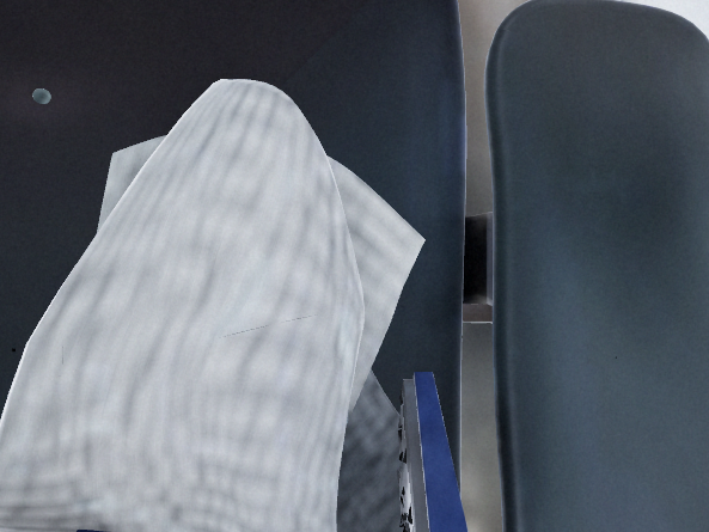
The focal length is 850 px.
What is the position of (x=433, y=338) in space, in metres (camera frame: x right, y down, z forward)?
(0.041, 0.038, 0.445)

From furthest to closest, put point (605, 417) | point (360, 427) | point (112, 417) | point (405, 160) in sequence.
point (405, 160) > point (605, 417) > point (360, 427) > point (112, 417)

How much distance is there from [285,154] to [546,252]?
16.1 cm

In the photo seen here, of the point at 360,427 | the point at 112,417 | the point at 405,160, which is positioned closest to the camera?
the point at 112,417

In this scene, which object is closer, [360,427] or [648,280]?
[360,427]

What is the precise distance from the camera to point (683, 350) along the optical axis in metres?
0.270

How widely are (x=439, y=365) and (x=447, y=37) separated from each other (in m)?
0.186

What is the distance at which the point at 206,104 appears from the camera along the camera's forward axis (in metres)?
0.147

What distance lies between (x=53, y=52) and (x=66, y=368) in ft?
1.343

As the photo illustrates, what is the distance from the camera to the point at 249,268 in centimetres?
12.8

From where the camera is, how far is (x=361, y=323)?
5.52 inches

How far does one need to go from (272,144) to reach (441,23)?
372 mm

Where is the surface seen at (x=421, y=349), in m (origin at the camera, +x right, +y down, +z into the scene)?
(0.035, 0.044, 0.443)

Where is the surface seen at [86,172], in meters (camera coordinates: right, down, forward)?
(-0.151, -0.053, 0.479)

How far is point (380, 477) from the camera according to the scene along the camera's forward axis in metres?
0.188

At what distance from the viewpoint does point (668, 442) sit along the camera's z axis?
26.6 centimetres

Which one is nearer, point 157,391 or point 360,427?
point 157,391

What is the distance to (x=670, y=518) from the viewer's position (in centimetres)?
26.3

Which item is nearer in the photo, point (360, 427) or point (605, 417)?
point (360, 427)

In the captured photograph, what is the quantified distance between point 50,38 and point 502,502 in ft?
1.226

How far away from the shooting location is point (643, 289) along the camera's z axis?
27.4cm

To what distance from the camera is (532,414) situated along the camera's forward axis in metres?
0.268

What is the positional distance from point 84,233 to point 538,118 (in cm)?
28.6
